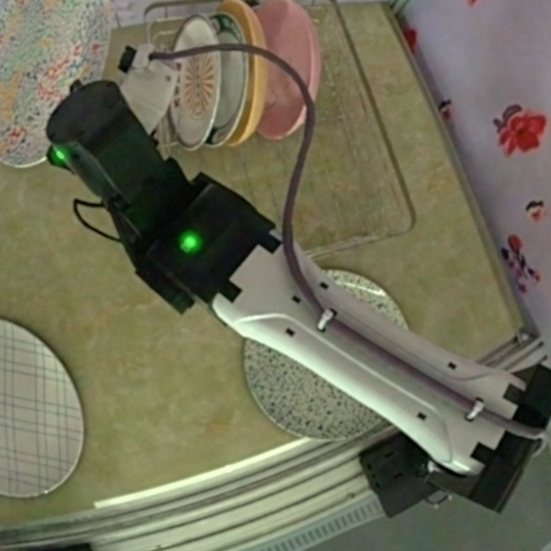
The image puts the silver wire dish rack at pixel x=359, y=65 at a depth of 57 cm.
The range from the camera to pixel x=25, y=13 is 42 cm.
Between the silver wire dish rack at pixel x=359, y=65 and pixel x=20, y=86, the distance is 47 cm.
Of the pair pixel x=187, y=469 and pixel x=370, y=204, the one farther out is pixel x=370, y=204.
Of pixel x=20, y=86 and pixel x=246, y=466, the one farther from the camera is pixel x=246, y=466.
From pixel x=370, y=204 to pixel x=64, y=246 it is 47 cm.
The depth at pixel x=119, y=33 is 61 cm.
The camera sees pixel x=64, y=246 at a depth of 57 cm.
